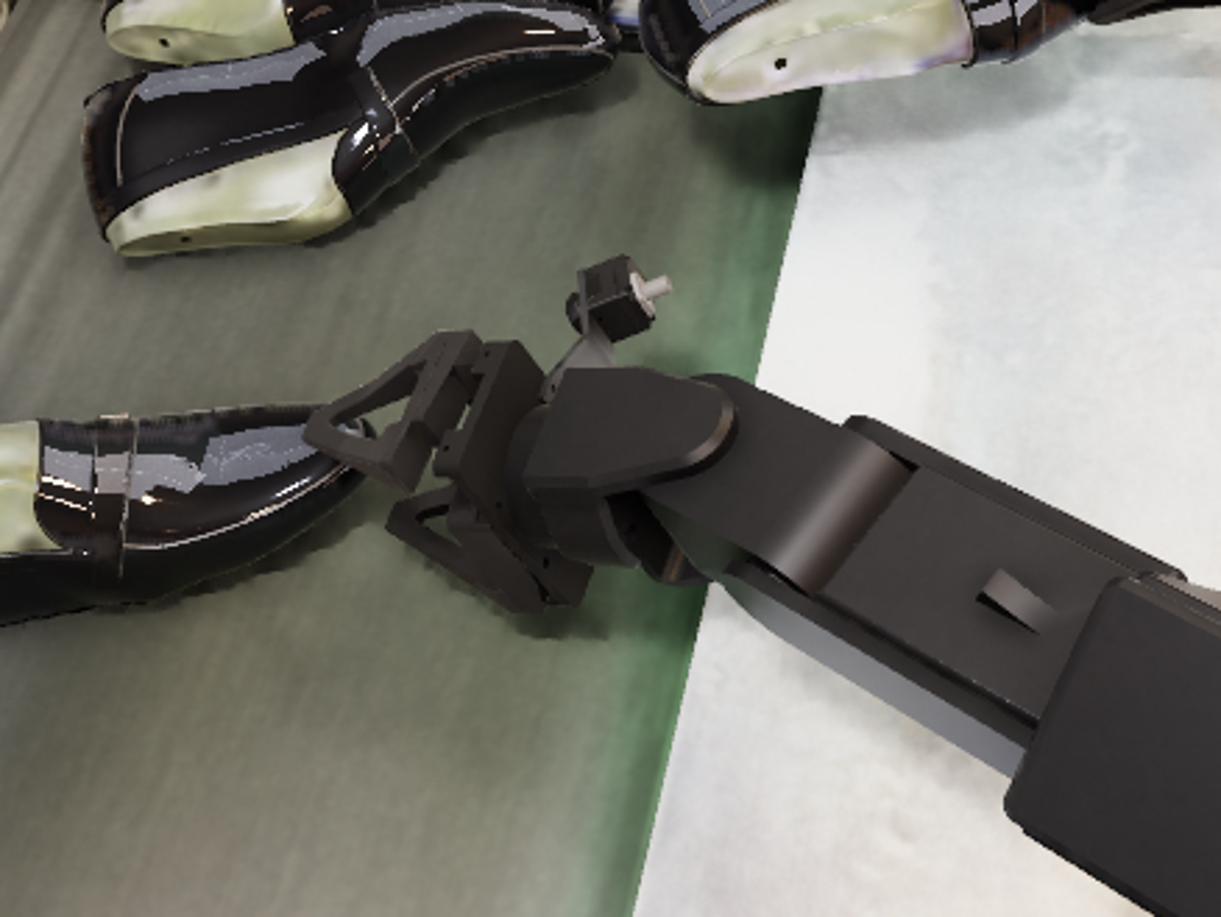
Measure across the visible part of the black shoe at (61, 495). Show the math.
Actual size ≈ 8.9 cm
Edge pixels: (45, 418), (85, 610)
Size in pixels = √((85 - 45)² + (610 - 418)²) = 196 px
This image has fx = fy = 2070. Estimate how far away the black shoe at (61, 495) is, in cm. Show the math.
Distance = focal length × actual size / size in pixels = 2070 × 8.9 / 196 = 94.0 cm
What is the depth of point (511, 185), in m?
1.061
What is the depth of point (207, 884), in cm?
83.8
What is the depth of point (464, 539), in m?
0.822
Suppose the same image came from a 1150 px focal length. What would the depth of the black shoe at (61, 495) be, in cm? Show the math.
Distance = focal length × actual size / size in pixels = 1150 × 8.9 / 196 = 52.2 cm
